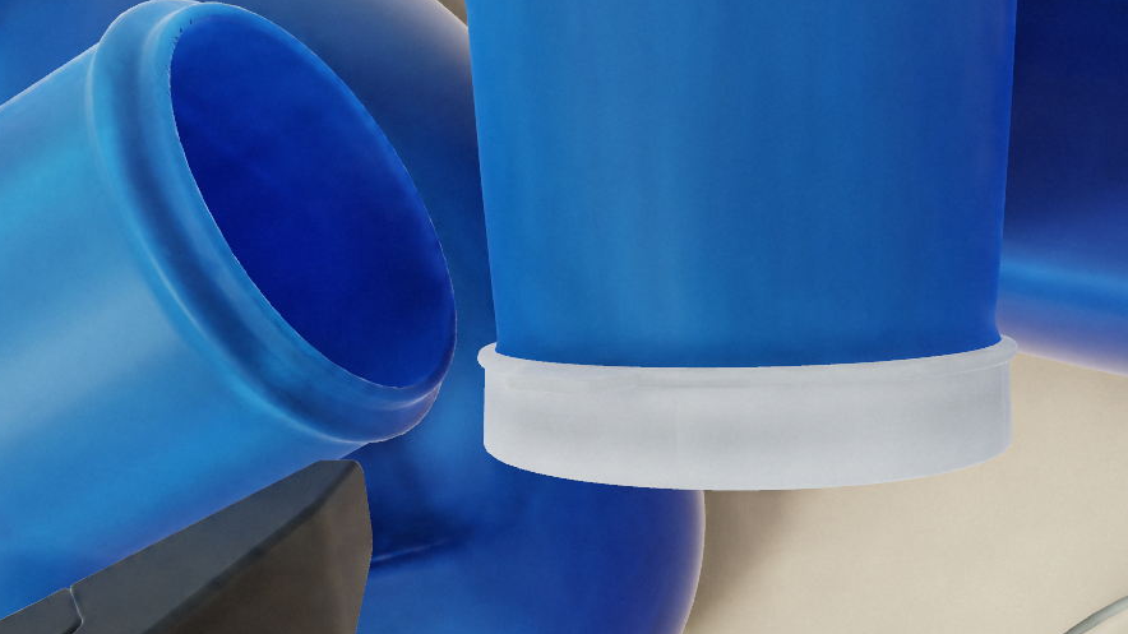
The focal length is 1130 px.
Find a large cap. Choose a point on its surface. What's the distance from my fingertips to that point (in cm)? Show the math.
Where the fingertips would meet: pixel (748, 505), depth ≈ 11.3 cm
Large cap: pixel (920, 412), depth ≈ 10.7 cm
Ahead = object depth - fingertip depth = 10.7 - 11.3 = -0.6 cm
Right of the fingertips ≈ 1.6 cm
Down from the fingertips ≈ -0.9 cm
Total distance = √(ahead² + right² + down²) = √((-0.6)² + 1.6² + (-0.9)²) = 1.9 cm
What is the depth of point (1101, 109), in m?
0.18
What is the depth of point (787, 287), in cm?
10.3
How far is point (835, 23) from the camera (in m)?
0.10
